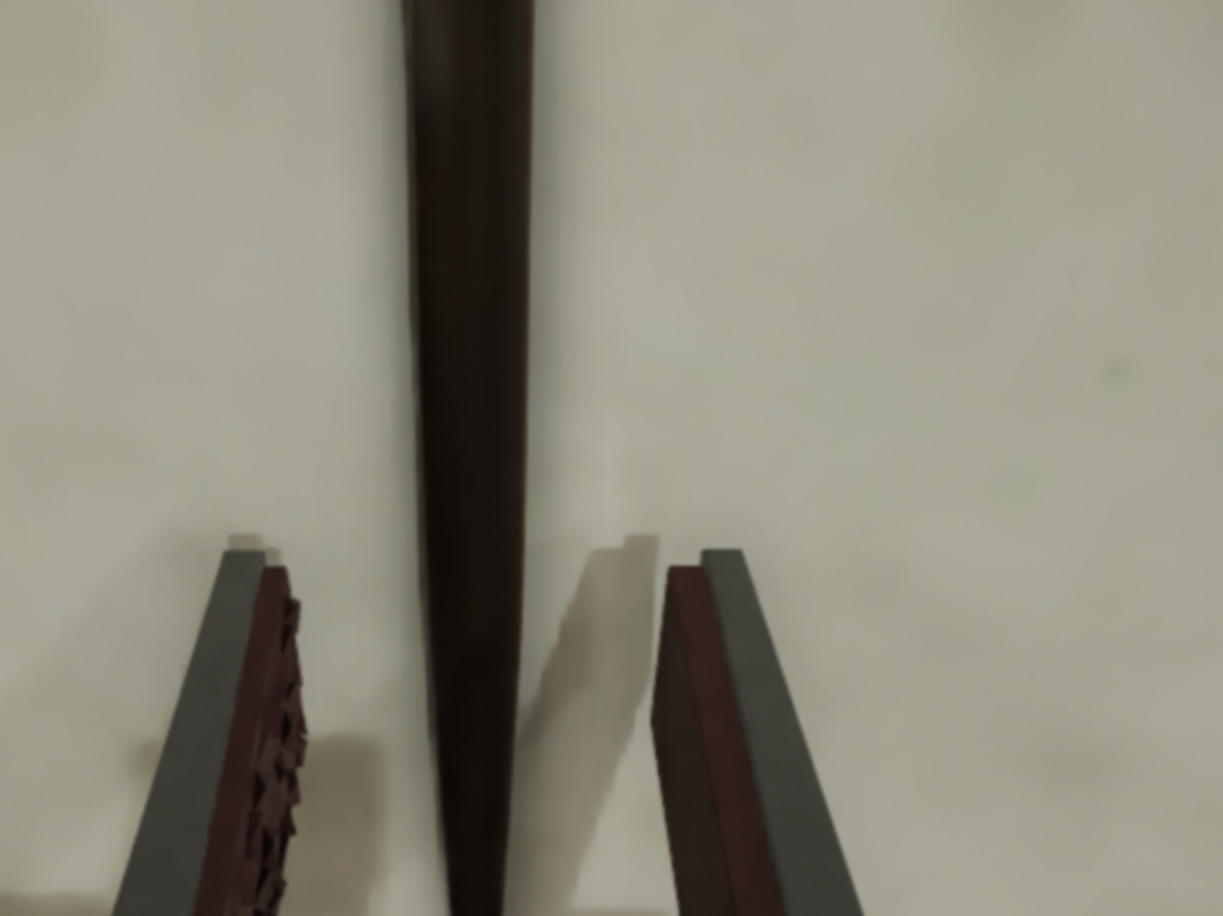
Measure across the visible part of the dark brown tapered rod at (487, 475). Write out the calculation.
Actual size ≈ 1.0 cm
Edges: (421, 475), (526, 475)
Size in pixels = 526 - 421 = 105 px
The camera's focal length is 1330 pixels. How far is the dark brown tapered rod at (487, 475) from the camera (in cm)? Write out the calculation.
Depth = focal length · actual size / size in pixels = 1330 · 1.0 / 105 = 12.7 cm
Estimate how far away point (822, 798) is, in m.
0.092
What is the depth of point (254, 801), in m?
0.096
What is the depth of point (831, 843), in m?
0.089
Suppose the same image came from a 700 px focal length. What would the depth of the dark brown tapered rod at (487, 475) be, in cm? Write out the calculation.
Depth = focal length · actual size / size in pixels = 700 · 1.0 / 105 = 6.7 cm
